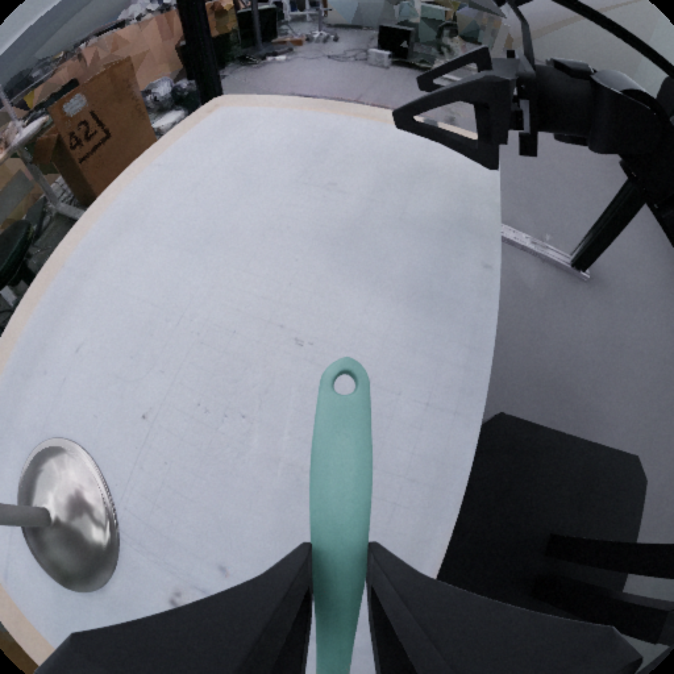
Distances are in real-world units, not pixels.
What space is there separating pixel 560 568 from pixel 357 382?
76.5 cm

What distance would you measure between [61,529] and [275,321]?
10.73 inches

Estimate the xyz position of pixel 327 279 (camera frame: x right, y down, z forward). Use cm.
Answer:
(-0.9, -5.2, 28.2)

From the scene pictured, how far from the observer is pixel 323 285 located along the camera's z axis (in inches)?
11.00

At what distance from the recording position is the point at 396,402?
0.771 ft

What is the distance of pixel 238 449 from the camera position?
0.22 meters

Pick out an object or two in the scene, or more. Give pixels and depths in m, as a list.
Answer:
- steel utensil stand (75, 535): 0.161 m
- green handled beige spatula (336, 427): 0.084 m

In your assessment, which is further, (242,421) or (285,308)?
(285,308)

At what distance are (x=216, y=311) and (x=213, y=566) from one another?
8.36 inches

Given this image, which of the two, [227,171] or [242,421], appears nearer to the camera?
[242,421]

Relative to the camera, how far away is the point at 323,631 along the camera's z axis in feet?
0.21

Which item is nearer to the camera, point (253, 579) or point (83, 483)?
point (253, 579)

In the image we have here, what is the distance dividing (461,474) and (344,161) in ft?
1.22

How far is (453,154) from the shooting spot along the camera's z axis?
379 mm

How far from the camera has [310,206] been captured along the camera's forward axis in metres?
0.32

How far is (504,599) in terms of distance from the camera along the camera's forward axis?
41.9cm

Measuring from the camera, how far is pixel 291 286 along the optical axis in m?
0.28

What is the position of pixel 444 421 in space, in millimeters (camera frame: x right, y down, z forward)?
(82, 65, 228)
